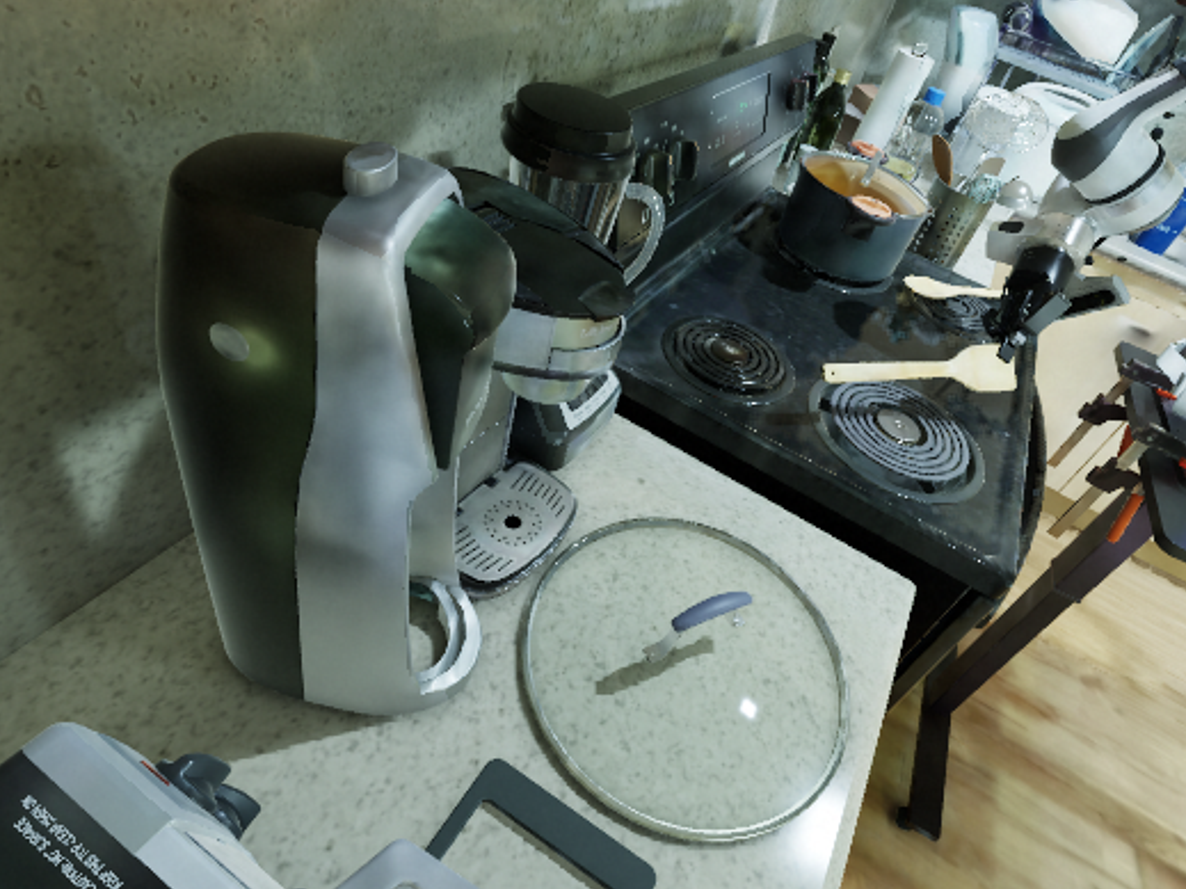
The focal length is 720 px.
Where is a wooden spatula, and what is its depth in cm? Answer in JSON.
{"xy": [986, 364], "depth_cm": 94.2}
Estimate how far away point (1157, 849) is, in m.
1.601
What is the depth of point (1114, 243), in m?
1.938
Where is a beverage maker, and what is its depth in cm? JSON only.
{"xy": [373, 254], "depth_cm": 31.2}
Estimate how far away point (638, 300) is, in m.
1.010
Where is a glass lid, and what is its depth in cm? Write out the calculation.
Pixel: (723, 737)
Edges: (560, 553), (811, 804)
Size in pixels = √((811 - 560)² + (804 - 553)²) = 355 px
True size ≈ 30.5 cm
Depth = focal length × true size / size in pixels = 720 × 30.5 / 355 = 61.9 cm
